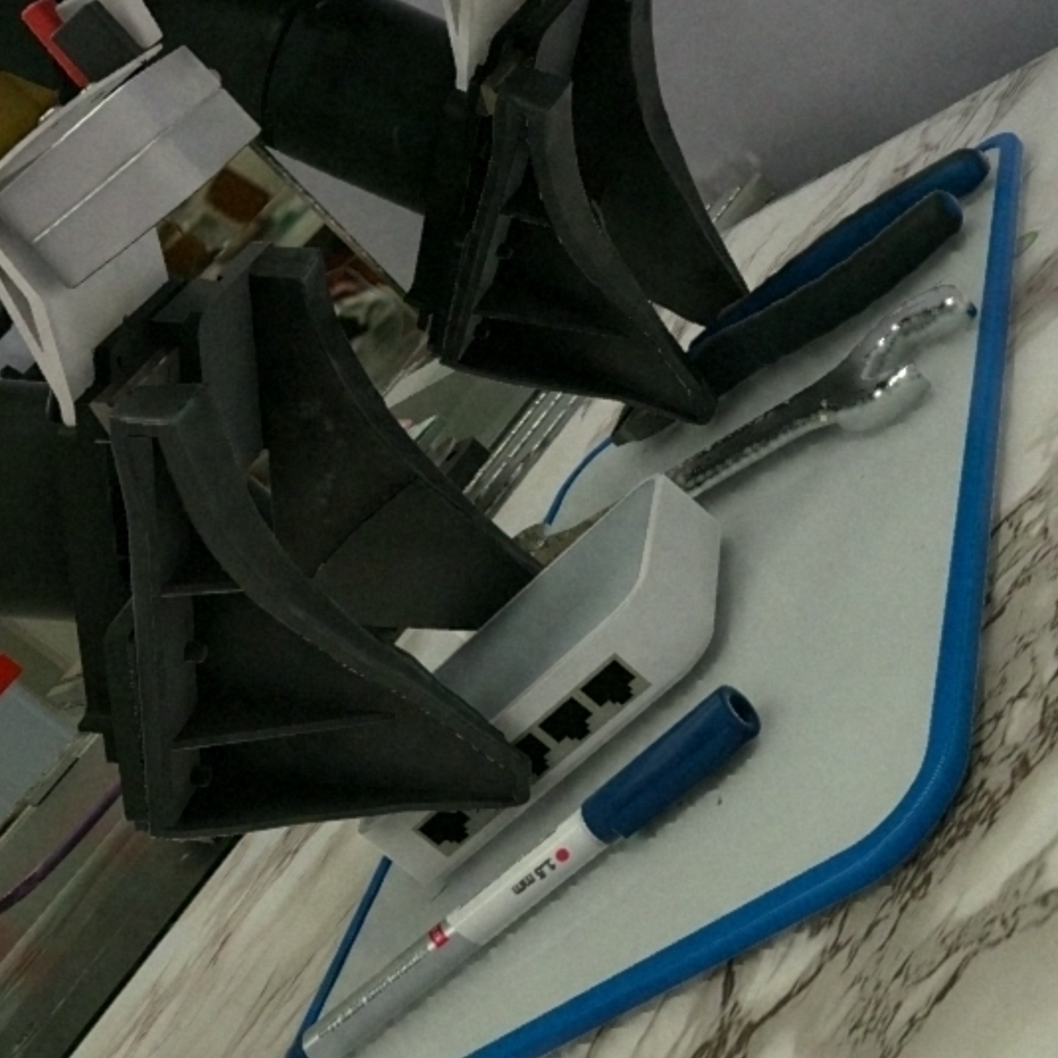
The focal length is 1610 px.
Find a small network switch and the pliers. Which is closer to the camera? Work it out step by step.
Small network switch: pixel (604, 673), depth ≈ 36.4 cm
Pliers: pixel (752, 331), depth ≈ 48.5 cm
Depths: 36.4 < 48.5
Answer: small network switch
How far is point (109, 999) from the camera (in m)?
0.569
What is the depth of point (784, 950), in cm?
26.9
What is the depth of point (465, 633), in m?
0.517
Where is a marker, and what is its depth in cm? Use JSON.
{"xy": [505, 902], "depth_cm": 34.0}
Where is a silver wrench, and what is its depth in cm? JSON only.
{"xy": [881, 386], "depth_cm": 38.5}
